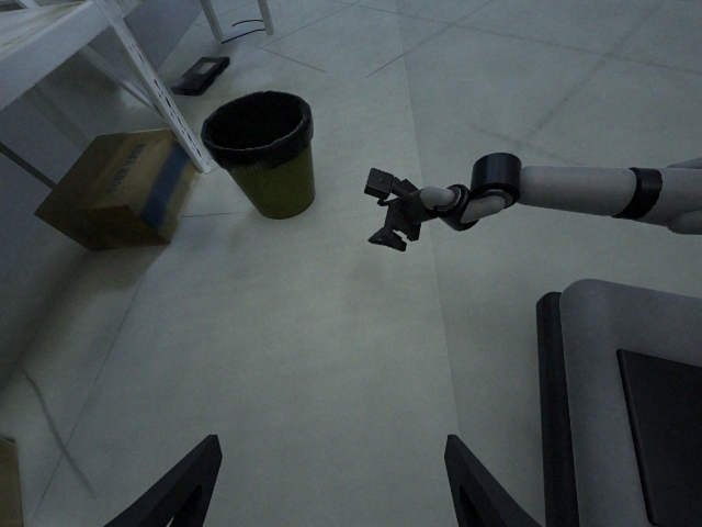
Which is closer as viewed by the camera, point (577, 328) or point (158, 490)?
point (158, 490)

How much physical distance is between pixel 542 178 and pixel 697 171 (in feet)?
0.52

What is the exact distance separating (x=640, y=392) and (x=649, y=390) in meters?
0.01

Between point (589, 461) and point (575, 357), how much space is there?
0.14 meters

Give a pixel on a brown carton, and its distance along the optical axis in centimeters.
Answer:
(124, 169), 81.0 centimeters

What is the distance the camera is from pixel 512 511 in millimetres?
73

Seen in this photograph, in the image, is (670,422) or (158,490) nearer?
(158,490)

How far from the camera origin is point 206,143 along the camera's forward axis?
67.6 cm

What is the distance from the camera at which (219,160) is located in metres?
0.67

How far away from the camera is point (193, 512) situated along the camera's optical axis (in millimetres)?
93

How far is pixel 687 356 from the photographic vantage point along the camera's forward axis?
39.1 cm

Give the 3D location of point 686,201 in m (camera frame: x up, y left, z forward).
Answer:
(0.071, -0.383, 0.317)

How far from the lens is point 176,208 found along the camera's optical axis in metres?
0.91

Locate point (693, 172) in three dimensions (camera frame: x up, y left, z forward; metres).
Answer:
(0.105, -0.396, 0.321)

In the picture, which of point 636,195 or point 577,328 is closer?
point 636,195

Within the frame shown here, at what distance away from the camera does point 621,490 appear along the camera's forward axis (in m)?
0.33

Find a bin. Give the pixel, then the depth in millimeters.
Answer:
(246, 135), 833 millimeters

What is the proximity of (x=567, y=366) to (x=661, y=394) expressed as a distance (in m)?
0.10

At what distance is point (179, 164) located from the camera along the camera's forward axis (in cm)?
93.9
